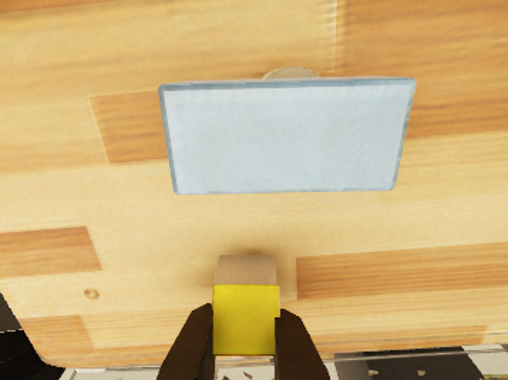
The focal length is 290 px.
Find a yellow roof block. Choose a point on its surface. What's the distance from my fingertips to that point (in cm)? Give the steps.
Where the fingertips would meet: pixel (246, 327), depth ≈ 13.0 cm
Yellow roof block: pixel (234, 306), depth ≈ 12.3 cm
Ahead = object depth − fingertip depth = 12.3 − 13.0 = -0.7 cm
Right of the fingertips ≈ -0.5 cm
Down from the fingertips ≈ -1.2 cm
Total distance = √(ahead² + right² + down²) = √((-0.7)² + (-0.5)² + (-1.2)²) = 1.5 cm
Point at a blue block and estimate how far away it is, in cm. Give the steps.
Location: (241, 128)
Edge pixels: (165, 138), (406, 132)
Span in pixels = √((406 − 165)² + (138 − 132)²) = 241 px
Physical span ≈ 5.9 cm
Depth = focal length × physical span / span in pixels = 290 × 5.9 / 241 = 7.1 cm
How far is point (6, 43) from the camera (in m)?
0.113
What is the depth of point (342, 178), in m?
0.075
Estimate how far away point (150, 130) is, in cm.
12.7
